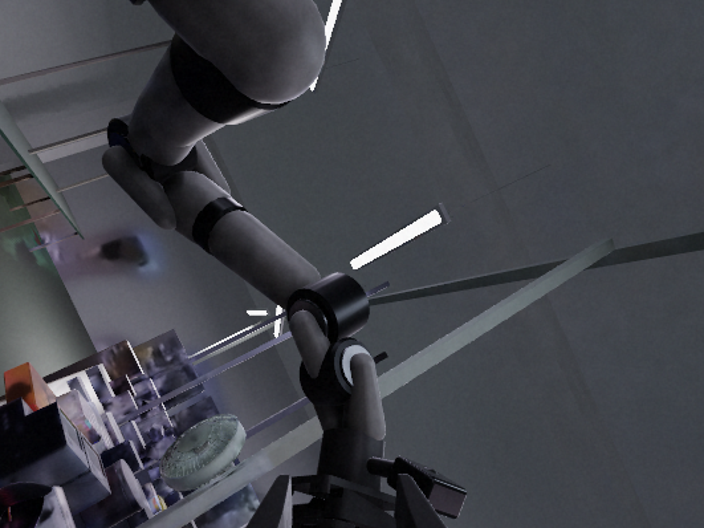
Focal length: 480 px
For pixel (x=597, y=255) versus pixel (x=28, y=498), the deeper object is pixel (x=597, y=255).
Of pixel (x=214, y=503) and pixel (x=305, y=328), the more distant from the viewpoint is pixel (x=214, y=503).
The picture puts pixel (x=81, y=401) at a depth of 136 centimeters.
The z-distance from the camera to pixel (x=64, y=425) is 101 centimeters.
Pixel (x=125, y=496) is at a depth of 136 centimeters.
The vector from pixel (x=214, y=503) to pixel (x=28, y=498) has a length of 45 centimeters.
